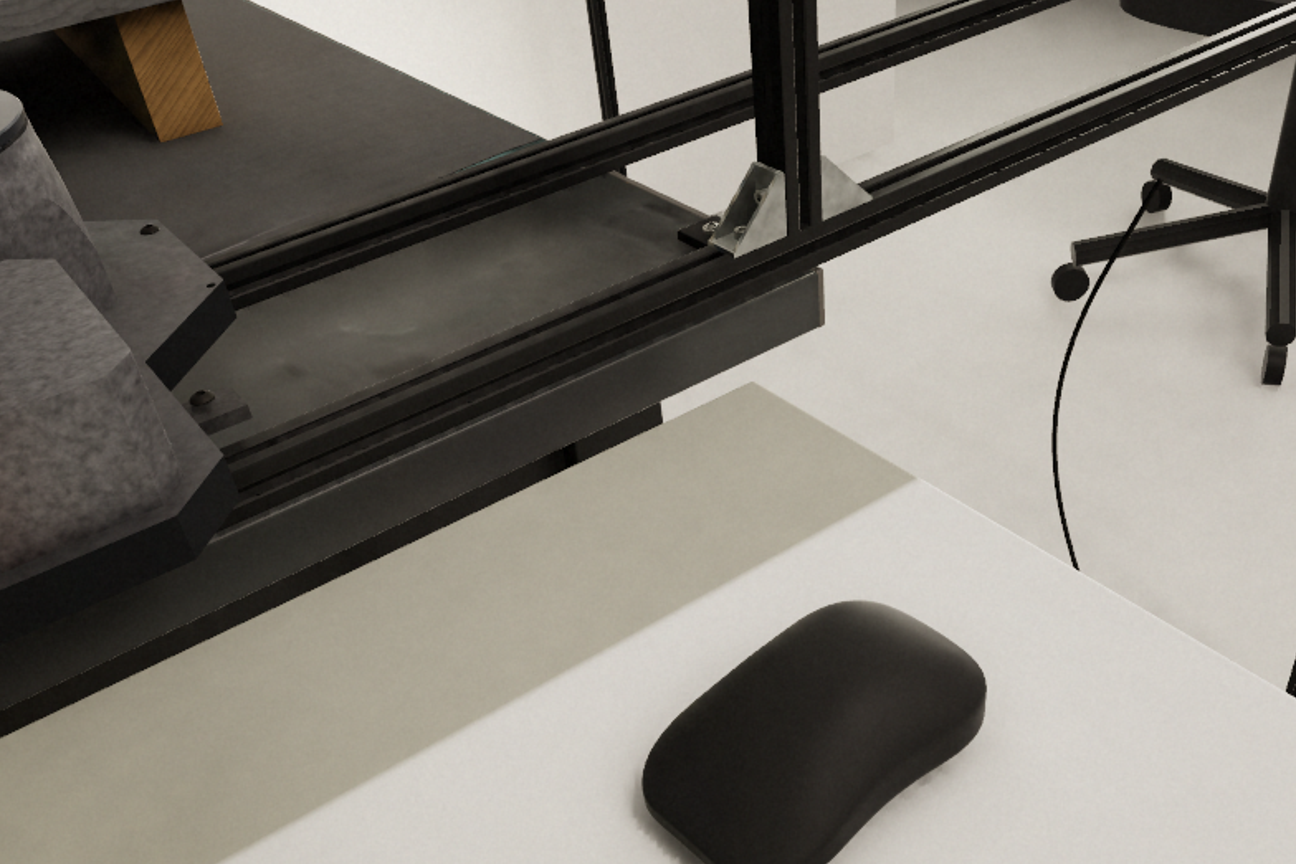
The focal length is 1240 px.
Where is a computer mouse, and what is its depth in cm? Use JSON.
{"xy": [781, 740], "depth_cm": 31.8}
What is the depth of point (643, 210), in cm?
61.9
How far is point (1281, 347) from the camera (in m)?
1.718
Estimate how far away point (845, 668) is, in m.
0.326
